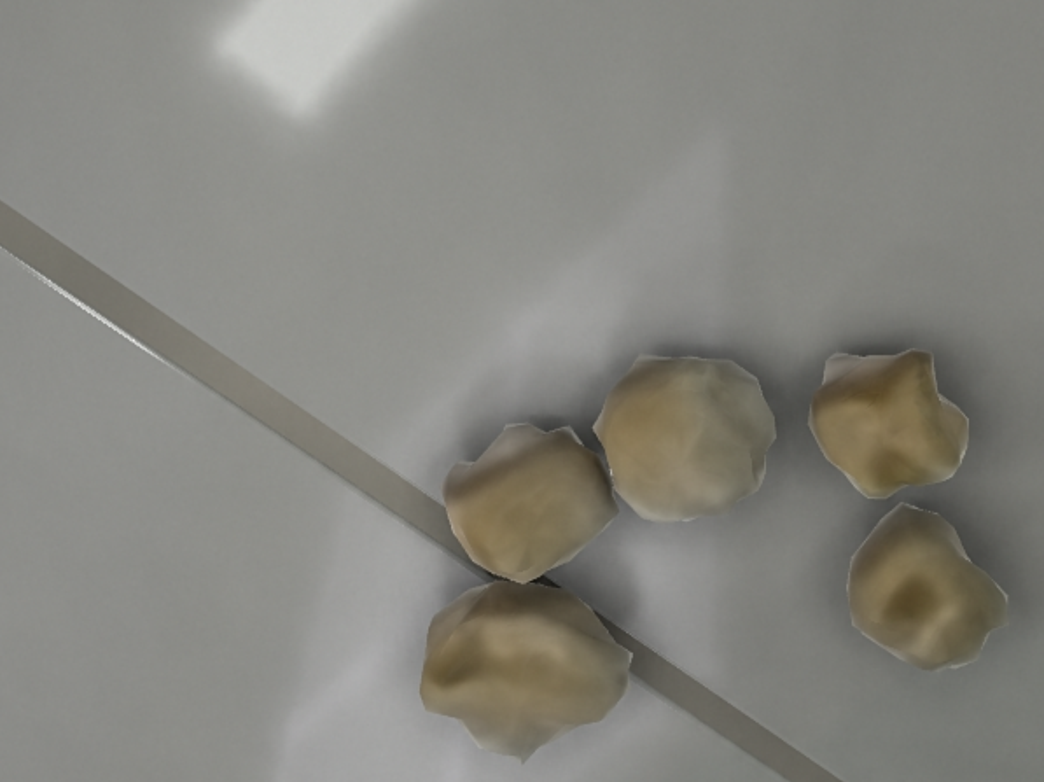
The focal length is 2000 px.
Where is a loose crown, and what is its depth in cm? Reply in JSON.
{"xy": [931, 585], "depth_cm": 15.9}
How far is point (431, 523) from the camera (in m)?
0.167
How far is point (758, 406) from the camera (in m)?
0.153
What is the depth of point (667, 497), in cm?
15.3
